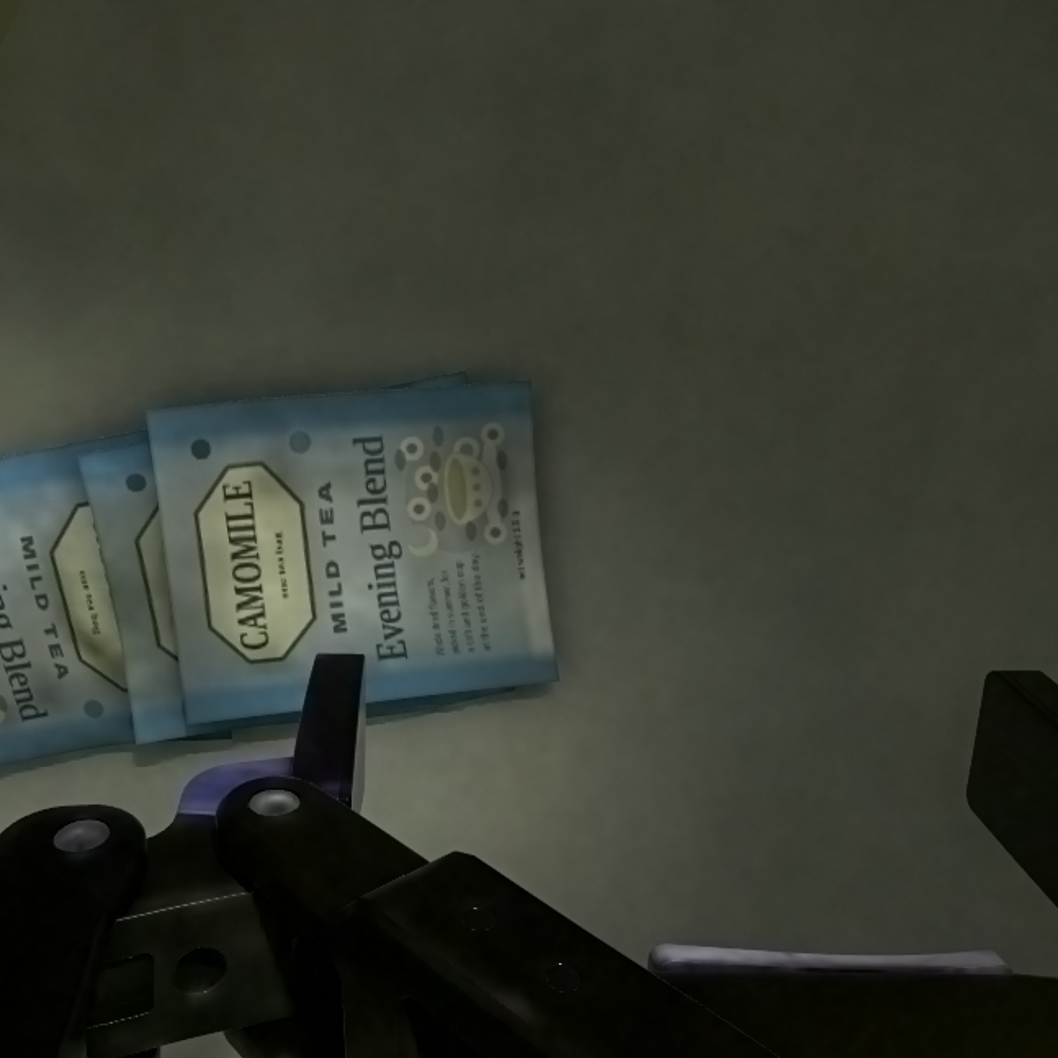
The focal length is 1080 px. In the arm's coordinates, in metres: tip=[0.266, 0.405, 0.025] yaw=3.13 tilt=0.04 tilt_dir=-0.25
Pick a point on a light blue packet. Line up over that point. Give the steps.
Light blue packet: at (448, 605)
Spot straight below the gripper: (599, 564)
Offset right in the image ≈ -0.031 m
Offset up in the image ≈ -0.007 m
Image right, in the arm's axes = (cos(yaw), sin(yaw)) = (cos(3.13), sin(3.13)) = (-1.000, 0.012)
Image up, in the arm's axes = (-sin(yaw), cos(yaw)) = (-0.012, -1.000)
Move = offset right × image right + offset up × image up = -0.031 × (-1.000, 0.012) + (-0.007) × (-0.012, -1.000) = (0.031, 0.007) m
Goal = tip + move = (0.266, 0.405) + (0.031, 0.007) = (0.297, 0.412) m
Length of the move = √(0.031² + 0.007²) = 0.032 m
Lined up before moving (within 0.02 m)? 0.032 ≥ 0.02, so no
